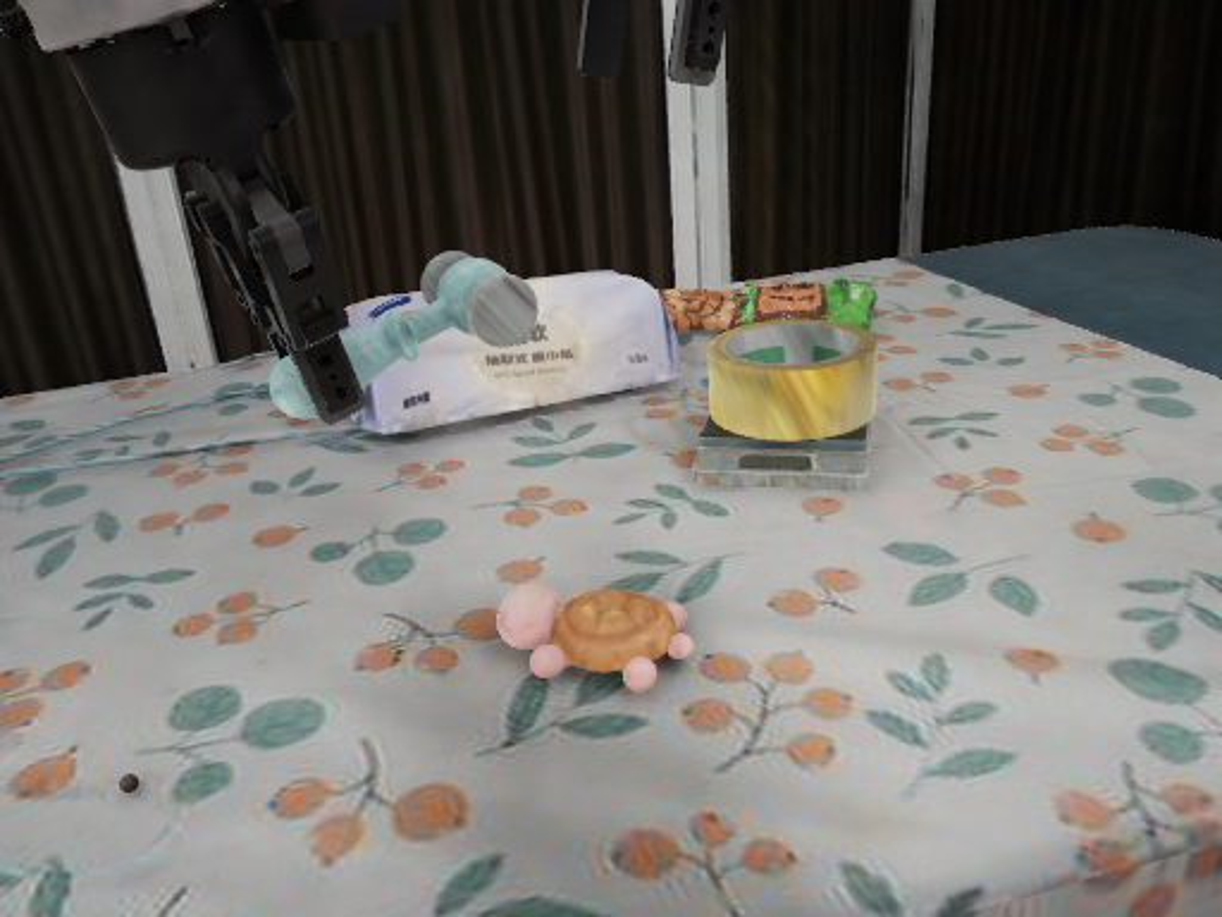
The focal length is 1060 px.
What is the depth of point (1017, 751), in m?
0.380
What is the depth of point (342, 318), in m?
0.435
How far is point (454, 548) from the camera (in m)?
0.559
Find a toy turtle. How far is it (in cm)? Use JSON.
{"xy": [621, 624], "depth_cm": 43.7}
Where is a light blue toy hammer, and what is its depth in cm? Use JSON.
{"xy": [466, 302], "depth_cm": 49.4}
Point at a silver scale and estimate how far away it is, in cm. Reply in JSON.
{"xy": [774, 466], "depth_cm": 59.5}
